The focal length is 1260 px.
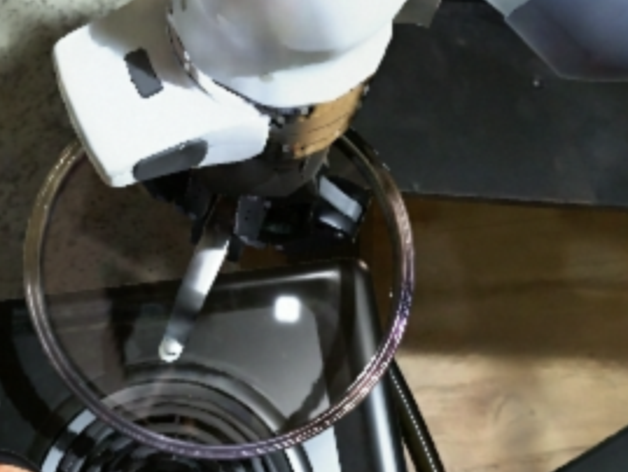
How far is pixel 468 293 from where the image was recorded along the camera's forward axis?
5.908 feet

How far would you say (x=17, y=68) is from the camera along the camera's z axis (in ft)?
2.928

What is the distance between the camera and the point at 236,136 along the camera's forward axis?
494mm

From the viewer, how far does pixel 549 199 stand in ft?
3.022

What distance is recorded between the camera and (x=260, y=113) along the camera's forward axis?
48.5cm

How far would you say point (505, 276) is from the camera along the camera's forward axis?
71.41 inches

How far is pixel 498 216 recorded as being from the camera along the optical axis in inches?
72.35

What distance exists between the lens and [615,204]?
926 mm
